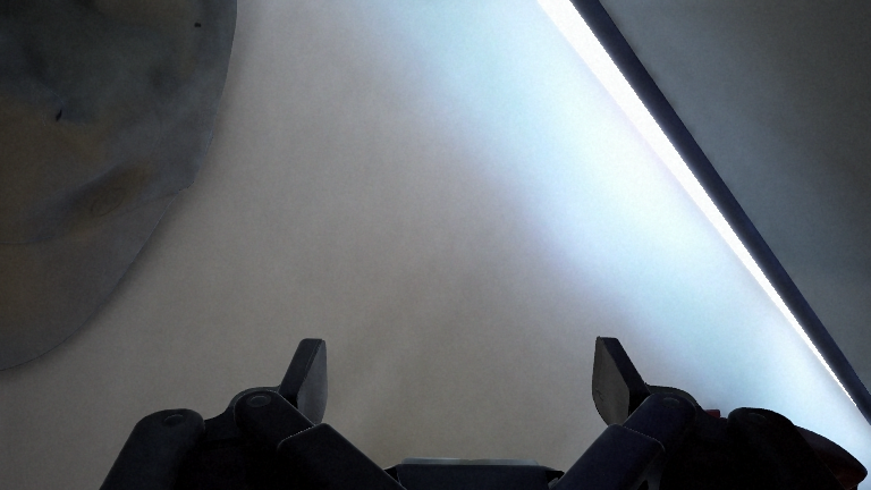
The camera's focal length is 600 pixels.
The horizontal and vertical correction to target pixel [133, 108] is 12 centimetres left and 8 centimetres up.
Lining my fingers up with pixel [23, 113] takes a sideways move of 15 centimetres left.
Along where the gripper points, the separation between its tips and pixel [839, 0] is 9 centimetres.
